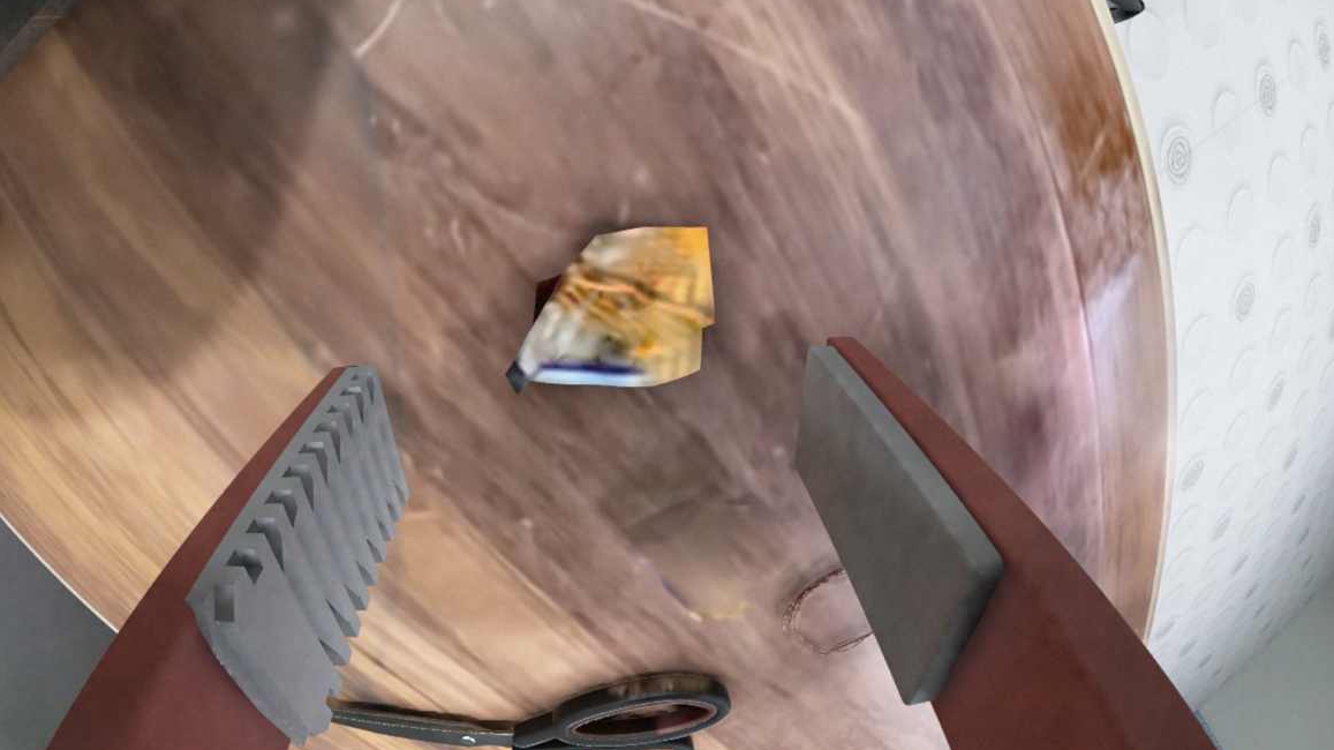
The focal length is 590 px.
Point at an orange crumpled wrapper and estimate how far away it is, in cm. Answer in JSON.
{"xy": [632, 338], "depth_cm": 10.3}
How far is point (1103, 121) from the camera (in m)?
0.086
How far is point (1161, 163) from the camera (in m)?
0.478
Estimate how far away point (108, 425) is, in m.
0.117
